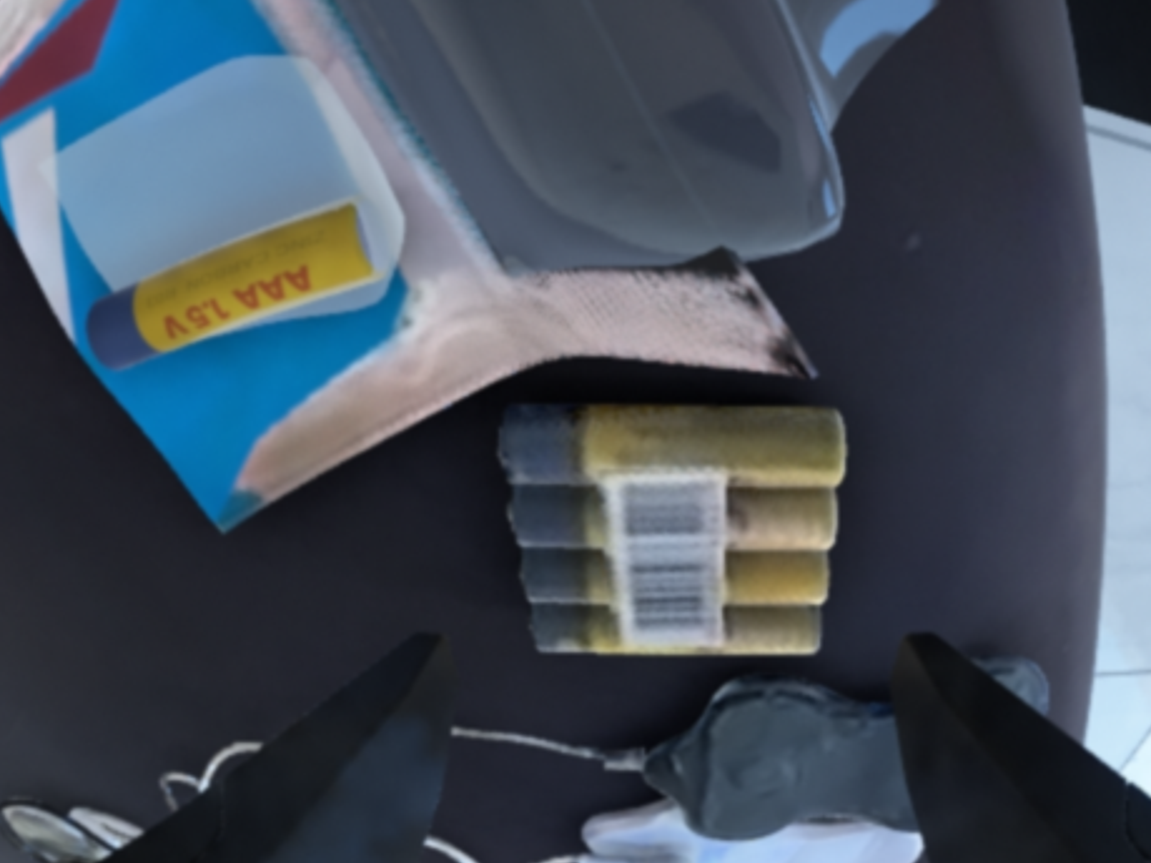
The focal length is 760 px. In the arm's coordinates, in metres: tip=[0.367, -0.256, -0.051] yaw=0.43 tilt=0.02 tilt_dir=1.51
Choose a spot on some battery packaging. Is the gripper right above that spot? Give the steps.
Battery packaging: pixel (139, 219)
Where the gripper would land: (673, 594)
Offset right in the picture ≈ -0.066 m
Offset up in the picture ≈ 0.056 m
Picture right, in the arm's axes = (cos(yaw), sin(yaw)) = (cos(0.43), sin(0.43)) = (0.909, 0.417)
Picture up, in the arm's axes = (-sin(yaw), cos(yaw)) = (-0.417, 0.909)
Move = offset right × picture right + offset up × picture up = -0.066 × (0.909, 0.417) + 0.056 × (-0.417, 0.909) = (-0.083, 0.023) m
Goal = tip + move = (0.367, -0.256) + (-0.083, 0.023) = (0.284, -0.233) m
Length of the move = √((-0.083)² + 0.023²) = 0.086 m
Lined up (within 0.02 m)? 0.086 ≥ 0.02, so no
